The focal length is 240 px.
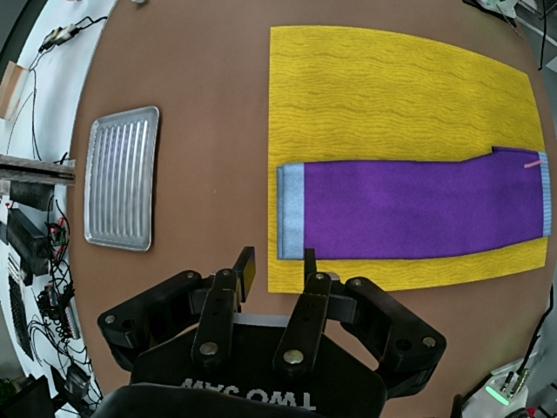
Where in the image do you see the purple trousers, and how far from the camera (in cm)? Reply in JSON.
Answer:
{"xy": [332, 192], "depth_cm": 26.2}

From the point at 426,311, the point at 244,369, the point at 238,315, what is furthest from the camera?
the point at 426,311

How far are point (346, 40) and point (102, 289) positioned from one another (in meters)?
0.623

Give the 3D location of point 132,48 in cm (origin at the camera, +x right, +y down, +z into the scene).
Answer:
(-32.3, -35.6, 38.2)

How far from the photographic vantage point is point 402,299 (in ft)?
1.098

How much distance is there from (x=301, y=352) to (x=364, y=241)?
216 mm

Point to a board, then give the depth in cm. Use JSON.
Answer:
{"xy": [461, 97], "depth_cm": 25.0}

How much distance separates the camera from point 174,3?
373 millimetres

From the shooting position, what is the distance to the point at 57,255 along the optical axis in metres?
0.398

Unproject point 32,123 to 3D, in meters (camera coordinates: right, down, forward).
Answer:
(-0.742, -0.259, 0.421)

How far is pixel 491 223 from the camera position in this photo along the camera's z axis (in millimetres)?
240

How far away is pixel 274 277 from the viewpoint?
0.278 metres

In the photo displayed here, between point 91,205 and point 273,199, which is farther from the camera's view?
point 91,205

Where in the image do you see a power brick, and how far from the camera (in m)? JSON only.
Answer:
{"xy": [64, 38], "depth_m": 0.400}

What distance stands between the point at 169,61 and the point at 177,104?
0.349 ft

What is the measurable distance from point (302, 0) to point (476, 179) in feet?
1.439

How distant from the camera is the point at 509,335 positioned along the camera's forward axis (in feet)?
1.000

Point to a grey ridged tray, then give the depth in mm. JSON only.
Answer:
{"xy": [124, 151], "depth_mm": 379}

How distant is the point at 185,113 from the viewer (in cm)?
36.7

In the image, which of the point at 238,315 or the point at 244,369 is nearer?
the point at 244,369

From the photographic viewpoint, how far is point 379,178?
257 mm
